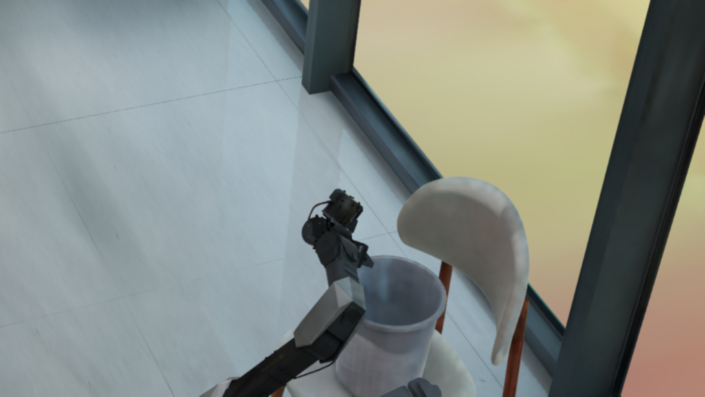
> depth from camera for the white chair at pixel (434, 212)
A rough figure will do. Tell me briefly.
Maybe 3.3 metres.
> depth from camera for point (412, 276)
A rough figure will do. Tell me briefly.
Maybe 3.2 metres.
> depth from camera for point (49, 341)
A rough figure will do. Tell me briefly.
Maybe 3.8 metres.
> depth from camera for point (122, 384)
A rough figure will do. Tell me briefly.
Maybe 3.8 metres.
